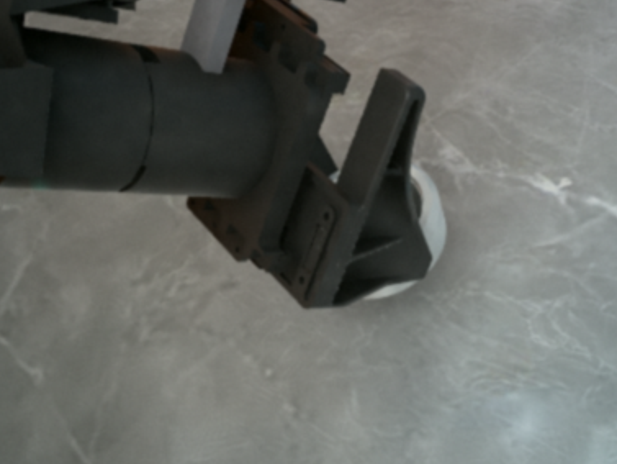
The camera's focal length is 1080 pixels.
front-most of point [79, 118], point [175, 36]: point [79, 118]
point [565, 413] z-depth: 49.2 cm
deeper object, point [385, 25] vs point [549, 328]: point [385, 25]
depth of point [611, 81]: 57.9 cm
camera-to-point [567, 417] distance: 49.1 cm
